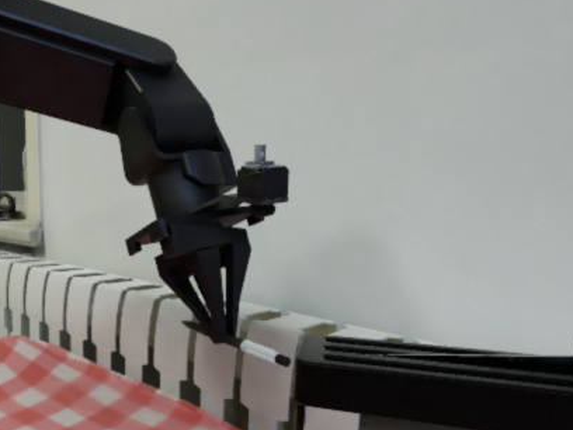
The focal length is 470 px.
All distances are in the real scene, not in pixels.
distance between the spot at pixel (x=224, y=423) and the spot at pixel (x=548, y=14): 0.46 m
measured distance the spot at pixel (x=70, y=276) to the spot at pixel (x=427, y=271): 0.51 m
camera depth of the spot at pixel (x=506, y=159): 0.46 m
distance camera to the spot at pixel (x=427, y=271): 0.49 m
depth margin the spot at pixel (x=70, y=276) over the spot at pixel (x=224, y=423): 0.20 m
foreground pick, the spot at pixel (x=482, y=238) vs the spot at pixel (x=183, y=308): The spot at pixel (x=482, y=238)
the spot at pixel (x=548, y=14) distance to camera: 0.45 m
